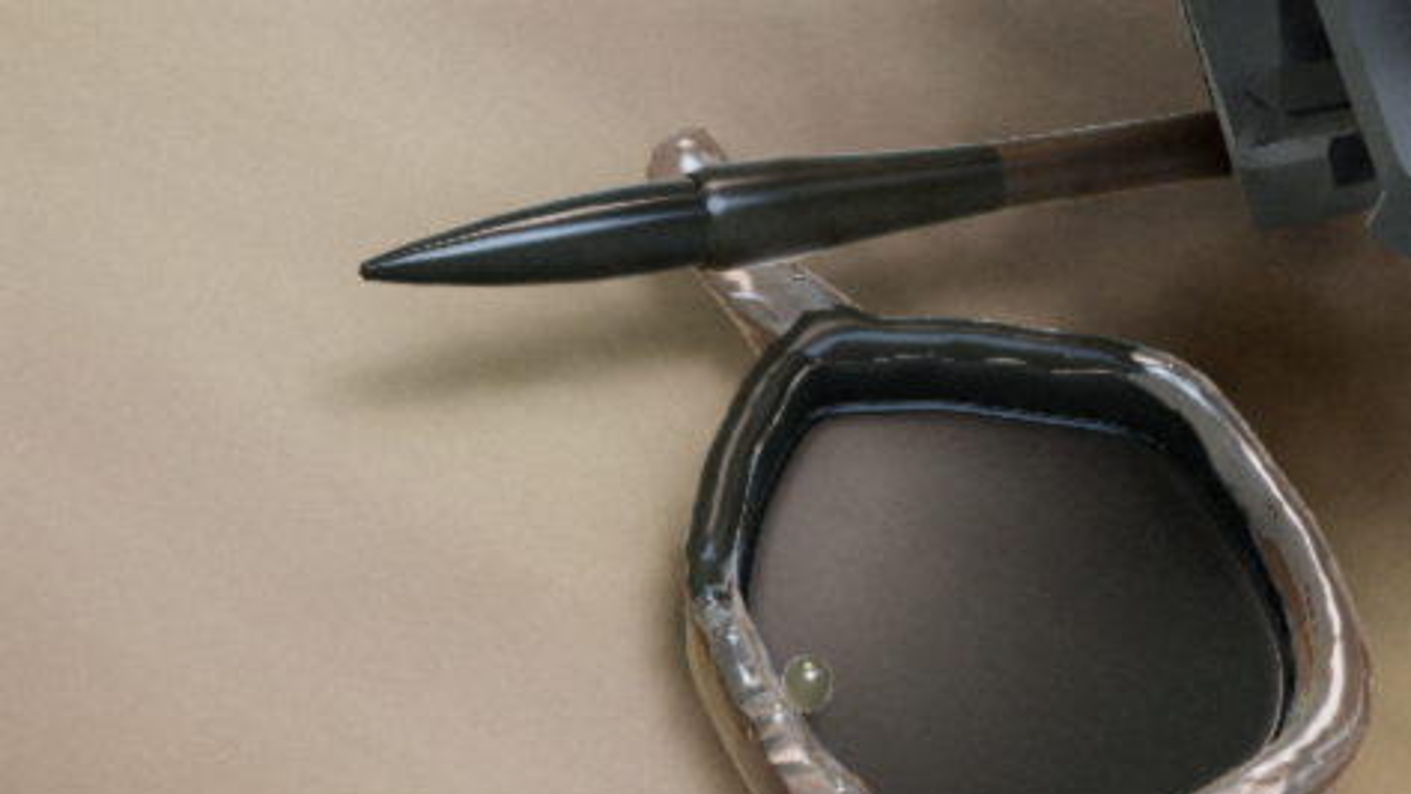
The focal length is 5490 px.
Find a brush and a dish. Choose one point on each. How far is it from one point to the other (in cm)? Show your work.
Brush: pixel (866, 207), depth ≈ 59.6 cm
Dish: pixel (911, 664), depth ≈ 57.9 cm
Offset in the image plane ≈ 5.0 cm
Depth offset = 59.6 - 57.9 = 1.7 cm
Distance = √(offset in the image plane² + depth offset²) = √(5.0² + 1.7²) = 5.3 cm
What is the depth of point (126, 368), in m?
0.60
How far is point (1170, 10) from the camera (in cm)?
65.1
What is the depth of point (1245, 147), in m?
0.55
